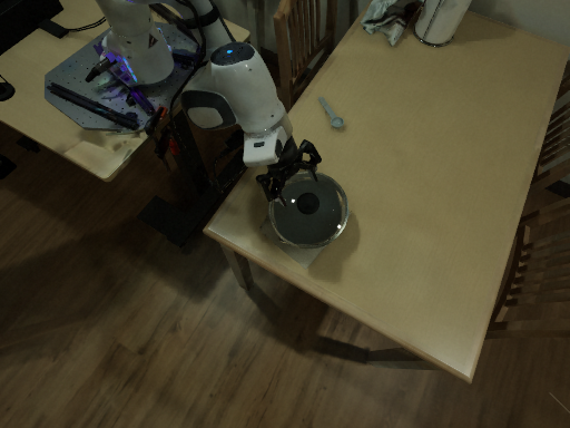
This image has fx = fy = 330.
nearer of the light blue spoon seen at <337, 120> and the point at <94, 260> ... the light blue spoon seen at <337, 120>
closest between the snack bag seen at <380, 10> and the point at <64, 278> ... the snack bag seen at <380, 10>
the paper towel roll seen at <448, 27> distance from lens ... 1.16 m
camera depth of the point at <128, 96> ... 0.97 m
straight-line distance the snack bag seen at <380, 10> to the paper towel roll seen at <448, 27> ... 0.24 m
